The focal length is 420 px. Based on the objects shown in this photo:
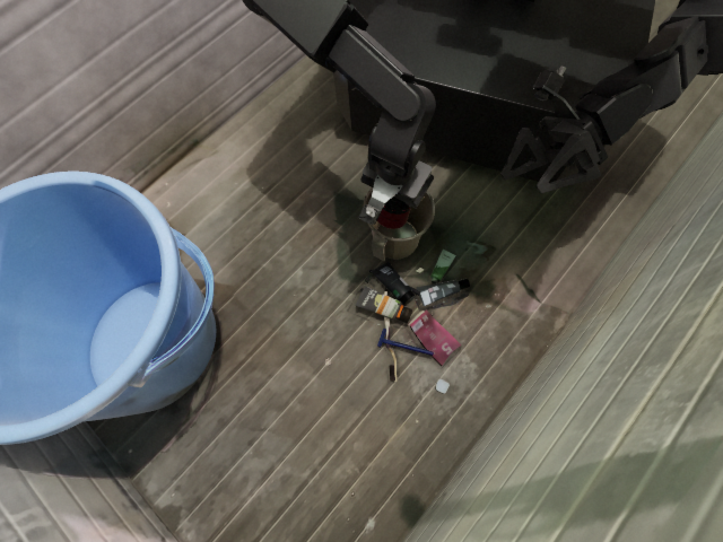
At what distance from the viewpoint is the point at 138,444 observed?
2.760 ft

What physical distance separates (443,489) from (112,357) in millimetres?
722

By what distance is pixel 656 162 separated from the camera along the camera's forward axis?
3.347 ft

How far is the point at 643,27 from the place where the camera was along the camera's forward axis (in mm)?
833

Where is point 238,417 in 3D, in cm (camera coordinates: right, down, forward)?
(-24.6, 29.4, 85.2)

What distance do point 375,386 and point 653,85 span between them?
2.218 ft

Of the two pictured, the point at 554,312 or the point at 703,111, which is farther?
the point at 703,111

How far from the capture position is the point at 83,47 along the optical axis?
2.408ft

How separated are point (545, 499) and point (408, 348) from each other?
474 millimetres

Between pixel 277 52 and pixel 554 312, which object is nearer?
pixel 554 312

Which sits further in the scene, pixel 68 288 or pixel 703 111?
pixel 703 111

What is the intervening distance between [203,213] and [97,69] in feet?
1.15

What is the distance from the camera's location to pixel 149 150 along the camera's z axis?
3.208 feet

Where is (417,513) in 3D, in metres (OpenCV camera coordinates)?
(0.103, 0.448, 0.784)

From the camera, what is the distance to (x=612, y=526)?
295 millimetres

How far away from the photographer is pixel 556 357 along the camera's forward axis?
746mm

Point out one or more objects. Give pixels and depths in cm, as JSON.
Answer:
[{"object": "small pink box", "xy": [436, 341], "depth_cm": 87.5}, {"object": "red cylinder", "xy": [391, 221], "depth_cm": 81.4}, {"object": "wash gel tube", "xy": [367, 298], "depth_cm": 89.3}]

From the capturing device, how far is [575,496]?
0.36 meters
